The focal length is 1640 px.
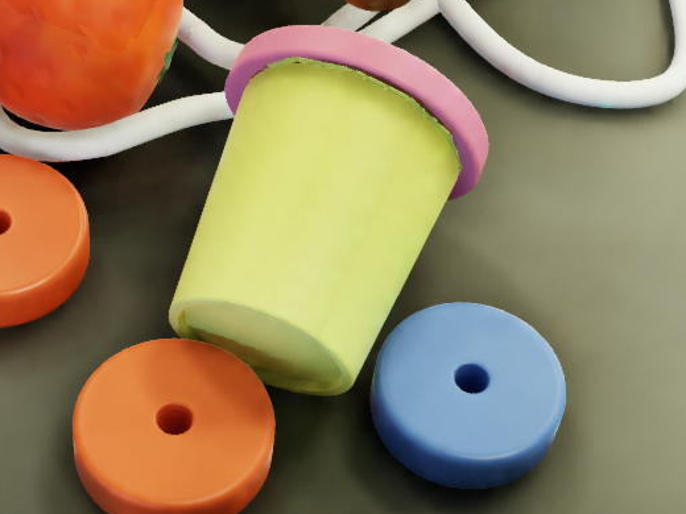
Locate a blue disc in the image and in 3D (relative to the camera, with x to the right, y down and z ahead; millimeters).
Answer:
[504, 382], at (30, 24, 306)

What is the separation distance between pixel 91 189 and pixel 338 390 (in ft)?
0.239

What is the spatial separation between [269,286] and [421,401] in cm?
3.7

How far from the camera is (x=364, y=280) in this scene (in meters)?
0.296

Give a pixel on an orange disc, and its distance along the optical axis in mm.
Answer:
(194, 451), 291 mm

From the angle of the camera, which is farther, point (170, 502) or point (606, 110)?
point (606, 110)

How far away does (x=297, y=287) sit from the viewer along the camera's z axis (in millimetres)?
289

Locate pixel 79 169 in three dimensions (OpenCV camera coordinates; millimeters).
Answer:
(-55, -18, 343)

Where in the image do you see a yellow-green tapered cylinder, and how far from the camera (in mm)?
[314, 174], 297 mm

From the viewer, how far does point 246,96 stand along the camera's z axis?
31.7 centimetres

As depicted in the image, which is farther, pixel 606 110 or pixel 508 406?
pixel 606 110

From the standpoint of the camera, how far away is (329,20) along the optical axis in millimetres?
368

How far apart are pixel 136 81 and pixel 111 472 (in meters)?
0.081

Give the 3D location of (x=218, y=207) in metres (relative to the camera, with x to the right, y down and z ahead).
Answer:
(-0.023, -0.009, 0.302)

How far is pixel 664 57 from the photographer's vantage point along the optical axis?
38.0 centimetres

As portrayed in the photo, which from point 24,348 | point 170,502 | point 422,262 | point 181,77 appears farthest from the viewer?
point 181,77

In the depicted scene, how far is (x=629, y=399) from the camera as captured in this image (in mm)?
321

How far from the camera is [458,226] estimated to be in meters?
0.343

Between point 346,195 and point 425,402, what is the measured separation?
0.041m

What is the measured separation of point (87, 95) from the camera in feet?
1.051
